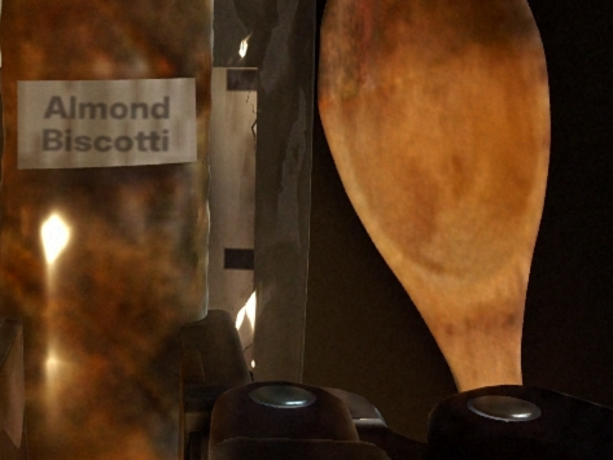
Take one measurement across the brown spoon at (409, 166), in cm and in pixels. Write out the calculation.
True span ~ 4.5 cm
Endpoints: (335, 166), (548, 166)
Span in the image = 548 - 335 = 213 px
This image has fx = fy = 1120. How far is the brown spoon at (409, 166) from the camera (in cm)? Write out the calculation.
Depth = focal length * true span / span in the image = 1120 * 4.5 / 213 = 23.7 cm
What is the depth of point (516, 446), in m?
0.08
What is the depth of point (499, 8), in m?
0.23
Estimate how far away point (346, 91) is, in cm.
23.1
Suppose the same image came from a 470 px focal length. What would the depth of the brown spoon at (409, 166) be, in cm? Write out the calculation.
Depth = focal length * true span / span in the image = 470 * 4.5 / 213 = 9.9 cm
